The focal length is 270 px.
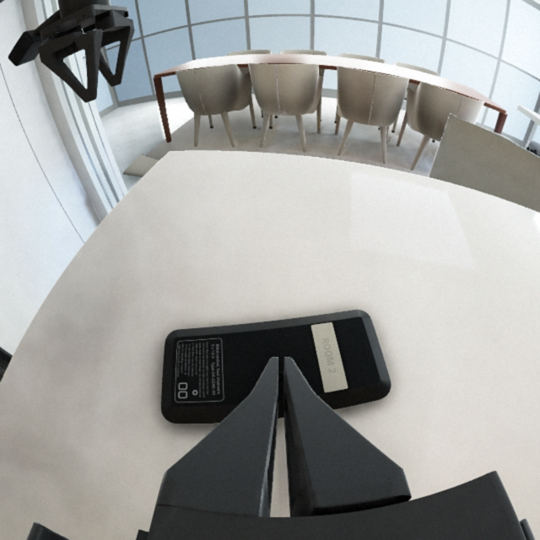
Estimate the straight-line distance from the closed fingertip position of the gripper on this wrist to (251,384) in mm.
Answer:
29

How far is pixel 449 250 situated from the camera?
0.202 meters

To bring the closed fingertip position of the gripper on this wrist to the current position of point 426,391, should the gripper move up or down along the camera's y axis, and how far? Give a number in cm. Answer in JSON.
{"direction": "down", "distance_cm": 3.0}

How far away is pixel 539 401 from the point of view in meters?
0.109

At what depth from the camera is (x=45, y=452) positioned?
104 mm

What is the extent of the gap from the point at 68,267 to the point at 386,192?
1.060ft

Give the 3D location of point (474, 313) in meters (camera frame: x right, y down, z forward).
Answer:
(0.154, 0.033, 0.162)

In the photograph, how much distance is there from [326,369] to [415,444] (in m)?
0.070

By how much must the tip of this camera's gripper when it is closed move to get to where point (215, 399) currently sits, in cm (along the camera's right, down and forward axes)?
(-3.3, 2.4, 1.3)

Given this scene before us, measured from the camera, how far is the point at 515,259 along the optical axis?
0.632ft

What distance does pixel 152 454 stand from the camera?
11.6 centimetres

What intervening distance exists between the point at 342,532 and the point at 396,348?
0.460ft

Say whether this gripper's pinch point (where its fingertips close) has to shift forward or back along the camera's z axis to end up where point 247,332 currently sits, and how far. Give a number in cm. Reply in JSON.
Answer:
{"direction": "forward", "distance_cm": 3.8}

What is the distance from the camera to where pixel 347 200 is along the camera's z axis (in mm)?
247

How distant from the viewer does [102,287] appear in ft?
0.626

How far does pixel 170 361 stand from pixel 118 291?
0.276 feet

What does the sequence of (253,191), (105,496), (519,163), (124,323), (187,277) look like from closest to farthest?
1. (105,496)
2. (124,323)
3. (187,277)
4. (253,191)
5. (519,163)

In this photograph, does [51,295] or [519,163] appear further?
[519,163]

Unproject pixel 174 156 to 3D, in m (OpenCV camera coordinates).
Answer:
(-0.129, -0.153, 0.327)

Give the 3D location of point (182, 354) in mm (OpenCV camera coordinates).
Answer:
(-50, 48, 143)

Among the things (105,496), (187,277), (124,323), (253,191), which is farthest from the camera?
(253,191)

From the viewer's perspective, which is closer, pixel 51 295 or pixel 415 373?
pixel 415 373

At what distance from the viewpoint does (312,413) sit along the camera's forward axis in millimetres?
64

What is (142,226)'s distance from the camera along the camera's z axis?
0.773 ft

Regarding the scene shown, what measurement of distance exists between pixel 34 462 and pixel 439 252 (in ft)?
1.151

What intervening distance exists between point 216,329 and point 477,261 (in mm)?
224
